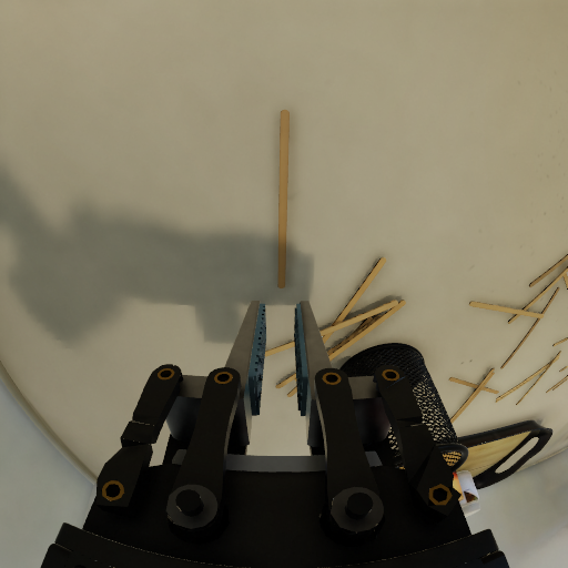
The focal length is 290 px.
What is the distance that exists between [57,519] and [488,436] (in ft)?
2.58

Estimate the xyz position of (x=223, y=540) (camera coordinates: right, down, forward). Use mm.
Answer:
(-13, 54, 44)

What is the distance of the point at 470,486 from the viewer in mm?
385

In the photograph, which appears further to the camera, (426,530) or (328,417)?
(328,417)

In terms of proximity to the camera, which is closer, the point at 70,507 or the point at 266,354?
the point at 266,354

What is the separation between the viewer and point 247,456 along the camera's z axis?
66mm

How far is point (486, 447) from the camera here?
0.37 m

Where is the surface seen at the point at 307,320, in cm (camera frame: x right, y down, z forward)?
(1.1, 1.7, 13.5)

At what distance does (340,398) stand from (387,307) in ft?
0.41

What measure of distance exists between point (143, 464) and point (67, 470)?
2.019 ft

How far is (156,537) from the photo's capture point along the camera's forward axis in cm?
4.2

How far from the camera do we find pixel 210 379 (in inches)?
3.46

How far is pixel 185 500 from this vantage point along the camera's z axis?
45 mm

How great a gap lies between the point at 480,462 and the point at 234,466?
2.037ft

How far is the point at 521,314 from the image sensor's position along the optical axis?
0.20 m

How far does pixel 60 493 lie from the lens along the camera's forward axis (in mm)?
341

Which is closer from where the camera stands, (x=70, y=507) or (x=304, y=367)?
(x=304, y=367)
